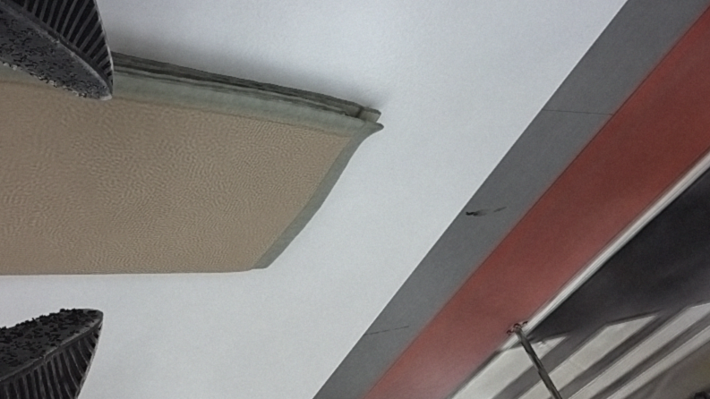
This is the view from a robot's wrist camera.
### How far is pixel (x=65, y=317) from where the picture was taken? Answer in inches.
7.1in

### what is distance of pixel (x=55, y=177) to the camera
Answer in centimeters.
33.8cm

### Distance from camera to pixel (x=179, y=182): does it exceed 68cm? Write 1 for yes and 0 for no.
0

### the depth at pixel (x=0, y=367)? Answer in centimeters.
13.7cm

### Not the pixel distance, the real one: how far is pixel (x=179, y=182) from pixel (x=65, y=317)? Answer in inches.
7.9in

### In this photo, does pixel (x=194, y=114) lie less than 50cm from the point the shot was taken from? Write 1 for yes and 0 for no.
1

